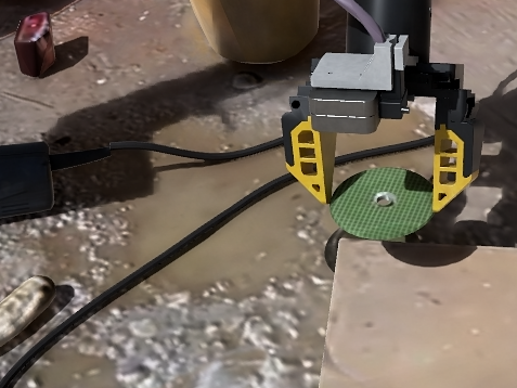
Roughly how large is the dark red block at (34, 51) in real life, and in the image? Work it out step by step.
Real size: about 5.7 cm
Opposite edges: (30, 15), (37, 76)
Size in the image = sqrt((37 - 30)^2 + (76 - 15)^2) = 61 px
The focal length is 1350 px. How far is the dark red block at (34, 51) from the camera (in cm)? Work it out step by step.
Depth = focal length * real size / size in the image = 1350 * 5.7 / 61 = 126.1 cm
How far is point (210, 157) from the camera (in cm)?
112.4
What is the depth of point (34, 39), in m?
1.22
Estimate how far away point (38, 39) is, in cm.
122.0
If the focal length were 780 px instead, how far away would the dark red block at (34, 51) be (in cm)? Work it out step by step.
Depth = focal length * real size / size in the image = 780 * 5.7 / 61 = 72.9 cm
